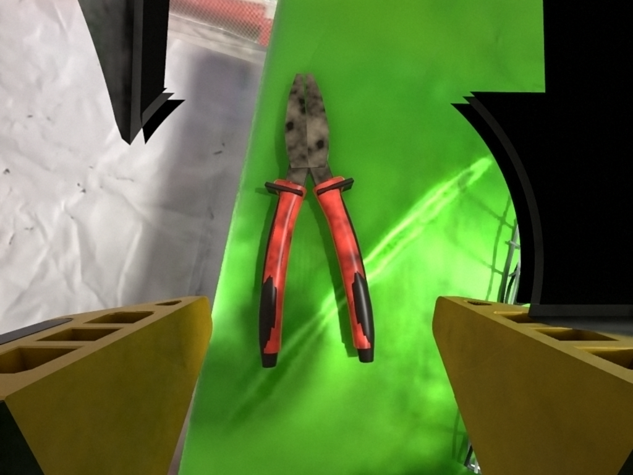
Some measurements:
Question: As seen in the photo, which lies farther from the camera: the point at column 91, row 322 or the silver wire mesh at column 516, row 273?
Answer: the silver wire mesh at column 516, row 273

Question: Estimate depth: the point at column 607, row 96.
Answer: ~15 mm

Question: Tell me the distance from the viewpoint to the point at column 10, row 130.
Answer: ~625 mm

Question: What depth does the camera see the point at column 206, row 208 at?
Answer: ~623 mm

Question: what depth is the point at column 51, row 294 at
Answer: ~627 mm

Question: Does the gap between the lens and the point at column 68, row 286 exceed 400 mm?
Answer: yes

